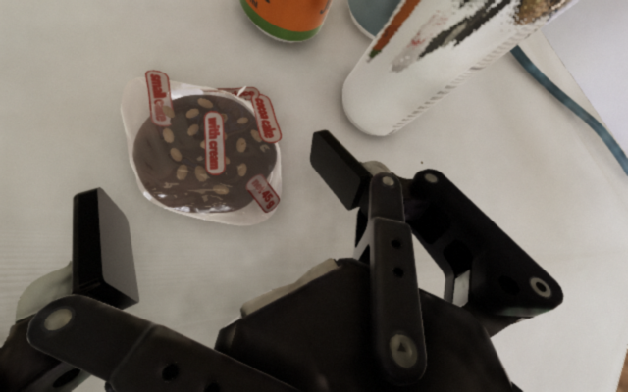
[request] Along the viewing direction, how far away is the dark teal cable at [546, 82]? Use inches.
[reply] Approximately 12.0 inches.
[request] Camera distance of pixel [454, 144]? Use inches.
[reply] Approximately 8.9 inches.
[request] Estimate how far from the lens pixel [275, 311] is. Use inches.
[reply] Approximately 2.4 inches.
[request] Estimate, in the real 3D scene, the distance from pixel [506, 157] to the dark teal cable at [546, 82]. Use inches.
[reply] Approximately 5.9 inches.
[request] how far away is pixel [92, 127] from the camera in this shot
Use inches.
[reply] Approximately 5.0 inches.
[request] Could you estimate how far pixel [221, 285] is from the camera? Use inches.
[reply] Approximately 5.2 inches.
